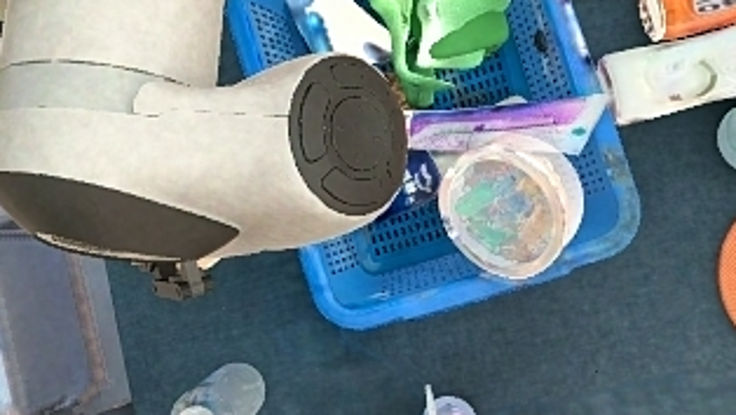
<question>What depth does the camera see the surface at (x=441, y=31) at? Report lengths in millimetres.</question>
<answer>698 millimeters.</answer>
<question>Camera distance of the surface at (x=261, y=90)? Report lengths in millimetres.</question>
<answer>322 millimeters.</answer>
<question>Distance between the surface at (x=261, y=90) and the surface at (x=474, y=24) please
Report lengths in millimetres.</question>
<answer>417 millimeters.</answer>
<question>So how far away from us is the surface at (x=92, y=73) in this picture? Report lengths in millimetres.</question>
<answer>310 millimeters.</answer>
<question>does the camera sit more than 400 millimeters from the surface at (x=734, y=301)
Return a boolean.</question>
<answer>True</answer>
